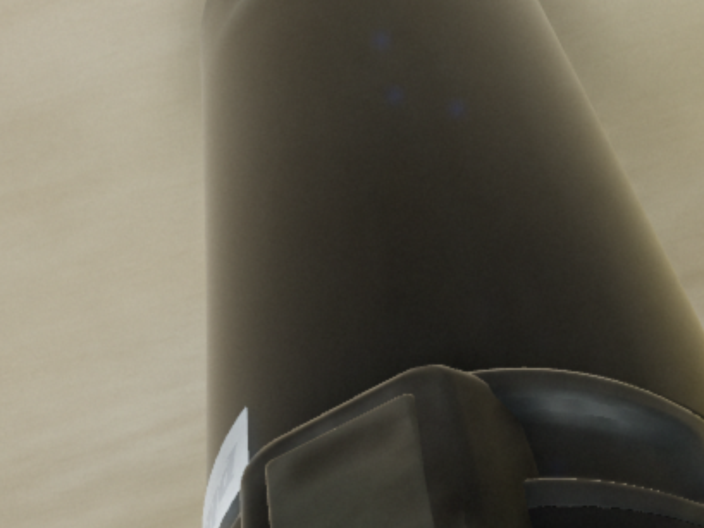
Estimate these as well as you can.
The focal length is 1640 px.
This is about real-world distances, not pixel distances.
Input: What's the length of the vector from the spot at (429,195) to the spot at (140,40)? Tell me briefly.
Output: Roughly 14.4 centimeters.
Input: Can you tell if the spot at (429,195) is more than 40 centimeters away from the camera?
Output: No
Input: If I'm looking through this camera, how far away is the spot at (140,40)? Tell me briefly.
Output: Depth: 32.2 centimeters.
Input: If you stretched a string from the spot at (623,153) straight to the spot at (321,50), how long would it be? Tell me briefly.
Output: 11.8 centimeters or so.
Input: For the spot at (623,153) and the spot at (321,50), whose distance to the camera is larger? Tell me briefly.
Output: It would be the spot at (623,153).
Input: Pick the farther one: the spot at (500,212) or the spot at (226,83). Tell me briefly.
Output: The spot at (226,83), it's more distant.
